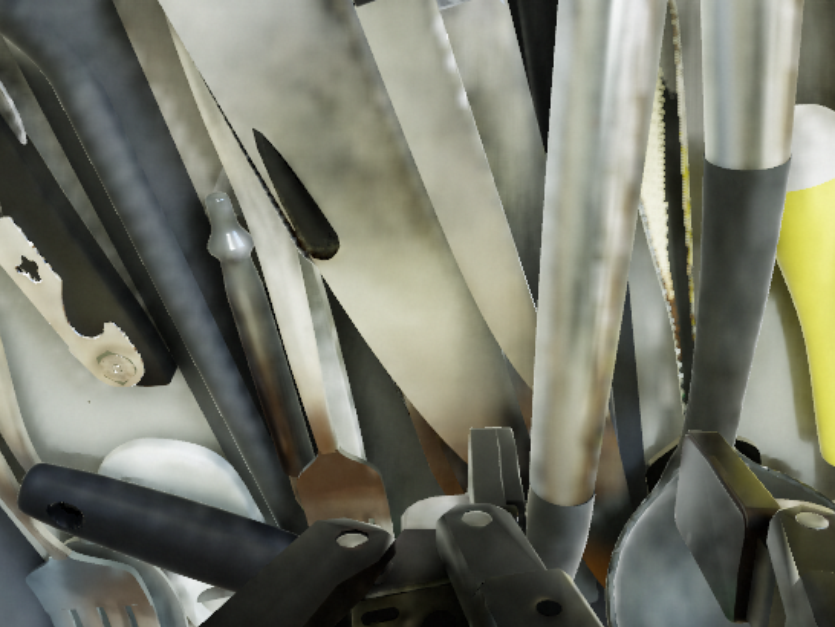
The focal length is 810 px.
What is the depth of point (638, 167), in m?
0.17
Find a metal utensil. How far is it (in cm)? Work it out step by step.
Location: (239, 292)
Opposite edges: (242, 345), (277, 333)
Size in the image = √((277 − 242)² + (345 − 333)²) = 37 px
Real size ≈ 1.0 cm
Distance = focal length × real size ÷ size in the image = 810 × 1.0 ÷ 37 = 21.9 cm
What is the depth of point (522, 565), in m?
0.11
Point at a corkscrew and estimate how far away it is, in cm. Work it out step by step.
Location: (54, 276)
Opposite edges: (9, 273), (87, 224)
Size in the image = √((87 − 9)² + (273 − 224)²) = 92 px
Real size ≈ 2.3 cm
Distance = focal length × real size ÷ size in the image = 810 × 2.3 ÷ 92 = 20.2 cm
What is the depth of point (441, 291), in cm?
20.6
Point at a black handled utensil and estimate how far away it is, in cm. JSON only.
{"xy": [54, 499], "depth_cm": 24.5}
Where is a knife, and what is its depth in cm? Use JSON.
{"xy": [409, 51], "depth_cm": 16.9}
